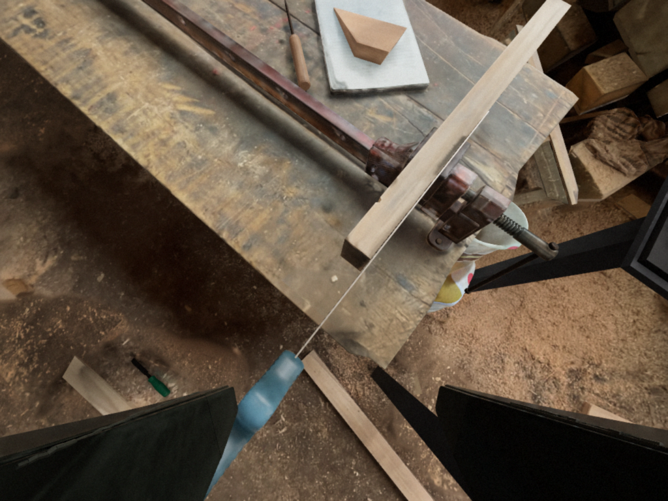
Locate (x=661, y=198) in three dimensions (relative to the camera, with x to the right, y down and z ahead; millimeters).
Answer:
(495, -78, 371)

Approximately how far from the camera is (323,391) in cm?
98.9

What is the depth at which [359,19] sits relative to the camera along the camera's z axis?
0.43 m

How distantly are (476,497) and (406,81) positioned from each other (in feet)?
1.65

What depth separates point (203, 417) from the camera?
6.4cm

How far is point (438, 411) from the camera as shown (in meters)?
0.09

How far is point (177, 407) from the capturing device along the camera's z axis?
5.4 centimetres

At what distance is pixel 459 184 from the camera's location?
26.3 centimetres

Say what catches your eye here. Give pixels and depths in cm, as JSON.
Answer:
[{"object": "board", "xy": [91, 381], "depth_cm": 93.3}, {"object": "long light brown wooden plank", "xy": [514, 59], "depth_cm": 27.7}, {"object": "wooden sawhorse", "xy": [548, 178], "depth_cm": 69.5}, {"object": "brown cloth rag", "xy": [625, 156], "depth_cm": 72.4}, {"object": "blue handled handsaw", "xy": [269, 398], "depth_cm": 13.8}, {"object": "tapered wooden offcut", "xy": [366, 44], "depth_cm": 39.8}]

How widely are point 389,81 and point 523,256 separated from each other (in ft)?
1.80

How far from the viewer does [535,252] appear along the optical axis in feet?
0.88

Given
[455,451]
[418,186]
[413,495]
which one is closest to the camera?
[455,451]

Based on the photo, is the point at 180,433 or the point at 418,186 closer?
the point at 180,433

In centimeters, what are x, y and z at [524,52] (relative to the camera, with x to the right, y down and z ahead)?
(21.8, -22.6, 28.0)

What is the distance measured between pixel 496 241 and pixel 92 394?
1402 millimetres

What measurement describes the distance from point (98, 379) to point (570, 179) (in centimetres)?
175.3

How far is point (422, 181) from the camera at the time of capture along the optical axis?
232 millimetres

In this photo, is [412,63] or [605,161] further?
[605,161]
